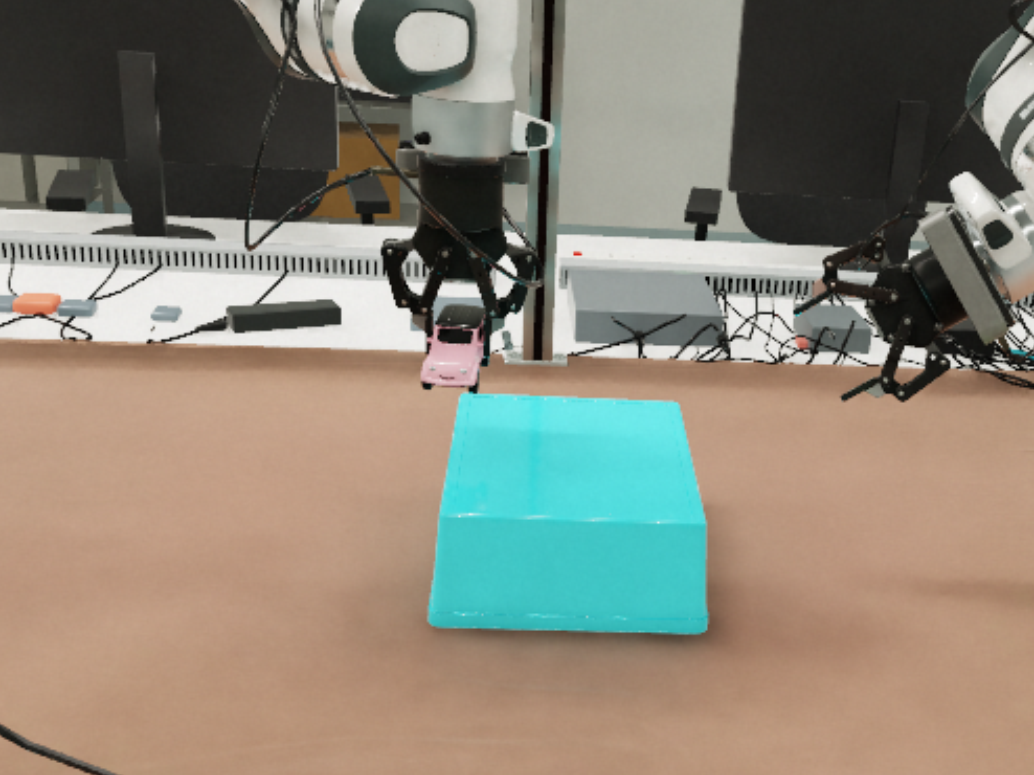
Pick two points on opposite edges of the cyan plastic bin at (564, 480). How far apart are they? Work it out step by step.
True span ~ 22.7 cm
Edges: (439, 510), (704, 516)
Span in pixels = sqrt((704 - 439)**2 + (516 - 510)**2) = 265 px
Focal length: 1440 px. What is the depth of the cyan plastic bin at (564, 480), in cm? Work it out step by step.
Depth = focal length * true span / span in pixels = 1440 * 22.7 / 265 = 123.4 cm
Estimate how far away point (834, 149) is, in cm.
244.5
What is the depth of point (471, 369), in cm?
128.6
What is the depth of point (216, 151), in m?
2.311
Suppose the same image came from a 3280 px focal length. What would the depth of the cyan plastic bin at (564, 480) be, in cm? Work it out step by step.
Depth = focal length * true span / span in pixels = 3280 * 22.7 / 265 = 281.0 cm
